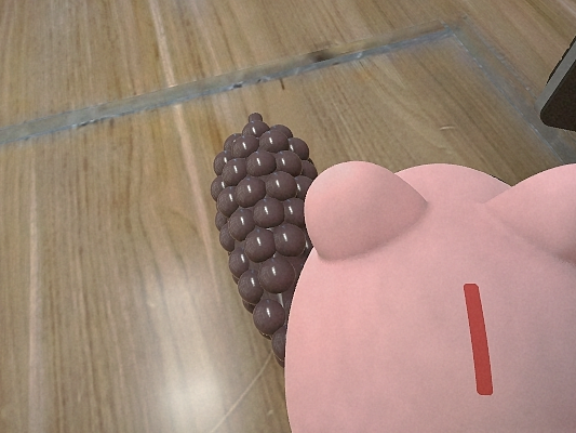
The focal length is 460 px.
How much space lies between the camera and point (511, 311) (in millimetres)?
135

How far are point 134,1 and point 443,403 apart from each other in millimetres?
441

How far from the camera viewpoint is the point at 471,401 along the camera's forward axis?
0.13 m

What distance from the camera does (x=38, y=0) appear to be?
445 millimetres

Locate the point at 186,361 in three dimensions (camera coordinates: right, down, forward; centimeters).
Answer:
(-5.4, 7.7, 24.8)

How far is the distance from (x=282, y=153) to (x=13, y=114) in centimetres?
24.4

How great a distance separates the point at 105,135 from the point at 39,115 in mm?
62

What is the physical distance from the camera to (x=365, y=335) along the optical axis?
0.14 metres

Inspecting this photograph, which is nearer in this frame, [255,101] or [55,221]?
[55,221]

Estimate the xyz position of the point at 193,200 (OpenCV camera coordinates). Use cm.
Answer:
(-6.2, -1.0, 30.5)

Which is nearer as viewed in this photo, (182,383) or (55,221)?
(182,383)

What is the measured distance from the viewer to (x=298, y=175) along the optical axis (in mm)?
250

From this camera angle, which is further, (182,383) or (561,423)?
(182,383)

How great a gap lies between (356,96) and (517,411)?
0.27m

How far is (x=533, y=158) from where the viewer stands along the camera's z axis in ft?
1.02

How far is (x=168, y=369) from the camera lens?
246 mm

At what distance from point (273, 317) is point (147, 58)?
0.901ft

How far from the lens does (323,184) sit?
0.15 metres

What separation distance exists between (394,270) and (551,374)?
0.166ft

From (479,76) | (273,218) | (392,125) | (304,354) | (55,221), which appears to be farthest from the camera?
(479,76)

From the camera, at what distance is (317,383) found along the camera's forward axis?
0.490ft

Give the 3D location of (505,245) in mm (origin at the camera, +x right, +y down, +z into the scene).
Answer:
(68, 9, 147)

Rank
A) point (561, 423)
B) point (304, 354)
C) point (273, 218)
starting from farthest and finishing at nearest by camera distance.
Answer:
point (273, 218) > point (304, 354) > point (561, 423)
